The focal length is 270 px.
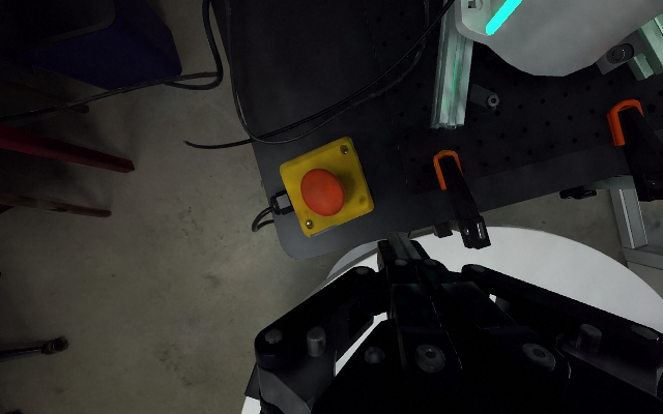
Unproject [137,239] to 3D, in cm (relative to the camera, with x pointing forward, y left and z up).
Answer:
(114.5, 83.6, -14.1)

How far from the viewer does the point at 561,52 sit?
224 mm

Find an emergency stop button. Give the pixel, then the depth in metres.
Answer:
(323, 203), 0.204 metres

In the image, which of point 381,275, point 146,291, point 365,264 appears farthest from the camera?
point 146,291

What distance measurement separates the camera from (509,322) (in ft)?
0.255

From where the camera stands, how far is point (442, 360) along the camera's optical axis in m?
0.061

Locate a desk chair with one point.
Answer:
(56, 344)

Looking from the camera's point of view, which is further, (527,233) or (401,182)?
(527,233)

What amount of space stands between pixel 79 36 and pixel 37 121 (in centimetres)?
66.6

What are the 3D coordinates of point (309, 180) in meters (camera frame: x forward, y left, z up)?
(0.204, 0.017, 0.020)

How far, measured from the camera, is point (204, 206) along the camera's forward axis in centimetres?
114.4

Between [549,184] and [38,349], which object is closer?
[549,184]

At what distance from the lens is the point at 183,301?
117.1 cm

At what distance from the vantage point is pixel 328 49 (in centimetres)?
29.4

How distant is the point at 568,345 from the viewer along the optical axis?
0.272 feet

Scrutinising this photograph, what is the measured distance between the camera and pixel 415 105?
0.289 m

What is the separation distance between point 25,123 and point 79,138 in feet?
0.720

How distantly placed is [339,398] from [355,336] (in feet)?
0.149

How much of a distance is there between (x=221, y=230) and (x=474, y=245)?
3.556 feet
